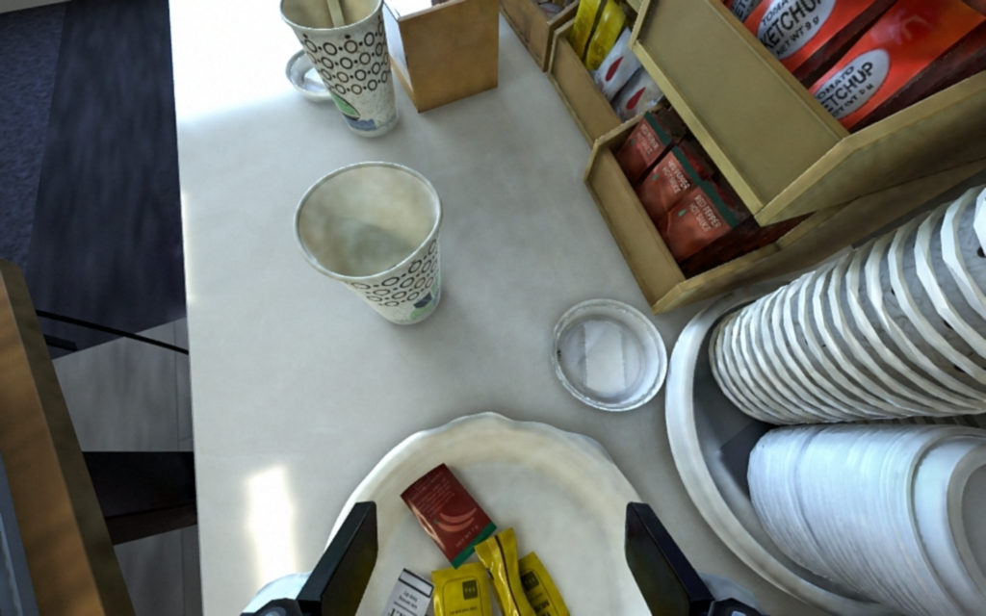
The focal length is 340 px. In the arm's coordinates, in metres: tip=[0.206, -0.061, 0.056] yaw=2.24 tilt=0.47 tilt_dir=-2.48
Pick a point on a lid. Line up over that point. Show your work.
Lid: pixel (598, 369)
Where the gripper would land: (495, 477)
Error right in the image: about 0.085 m
Error up in the image: about 0.080 m
Image right, in the arm's axes = (cos(yaw), sin(yaw)) = (cos(2.24), sin(2.24)) = (-0.620, 0.784)
Image up, in the arm's axes = (-sin(yaw), cos(yaw)) = (-0.784, -0.620)
Move = error right * image right + error up * image up = 0.085 * (-0.620, 0.784) + 0.080 * (-0.784, -0.620) = (-0.115, 0.017) m
Target = tip + move = (0.206, -0.061) + (-0.115, 0.017) = (0.091, -0.044) m
Distance to move = sqrt((-0.115)^2 + 0.017^2) = 0.116 m
Lined up already (within 0.02 m)? 0.116 >= 0.02, so no
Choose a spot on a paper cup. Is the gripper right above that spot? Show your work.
Paper cup: pixel (379, 208)
Where the gripper would land: (495, 477)
Error right in the image: about -0.088 m
Error up in the image: about 0.184 m
Image right, in the arm's axes = (cos(yaw), sin(yaw)) = (cos(2.24), sin(2.24)) = (-0.620, 0.784)
Image up, in the arm's axes = (-sin(yaw), cos(yaw)) = (-0.784, -0.620)
Move = error right * image right + error up * image up = -0.088 * (-0.620, 0.784) + 0.184 * (-0.784, -0.620) = (-0.090, -0.183) m
Target = tip + move = (0.206, -0.061) + (-0.090, -0.183) = (0.116, -0.244) m
Distance to move = sqrt((-0.090)^2 + (-0.183)^2) = 0.204 m
Lined up (within 0.02 m)? 0.204 >= 0.02, so no
